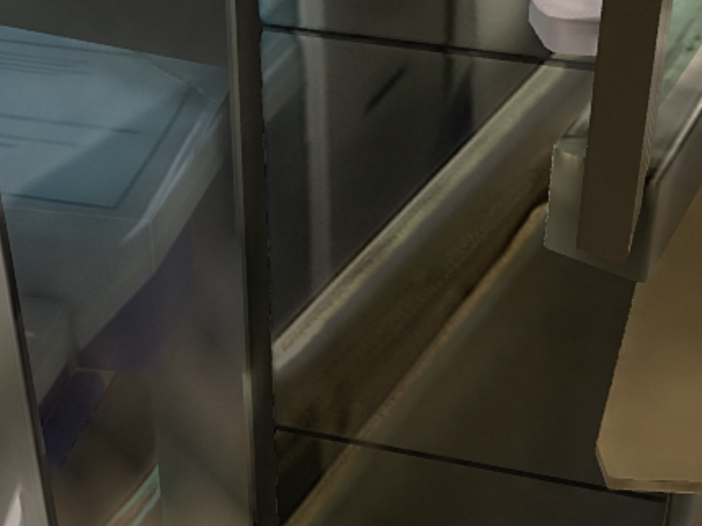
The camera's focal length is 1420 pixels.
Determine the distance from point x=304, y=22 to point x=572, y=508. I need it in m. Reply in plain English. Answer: The real-world distance between point x=304, y=22 and point x=572, y=508 is approximately 0.375 meters.
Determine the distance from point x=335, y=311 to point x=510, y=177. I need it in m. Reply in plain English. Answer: The real-world distance between point x=335, y=311 and point x=510, y=177 is approximately 0.156 meters.
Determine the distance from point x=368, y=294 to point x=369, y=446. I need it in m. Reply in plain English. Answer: The real-world distance between point x=368, y=294 and point x=369, y=446 is approximately 0.129 meters.
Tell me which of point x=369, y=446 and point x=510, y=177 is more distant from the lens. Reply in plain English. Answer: Of point x=369, y=446 and point x=510, y=177, the more distant from the viewpoint is point x=369, y=446.
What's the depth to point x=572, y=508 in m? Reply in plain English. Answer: The camera's distance to point x=572, y=508 comes out to 0.943 meters.
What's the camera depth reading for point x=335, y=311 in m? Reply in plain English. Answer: From the look of it, point x=335, y=311 is 0.899 meters from the camera.
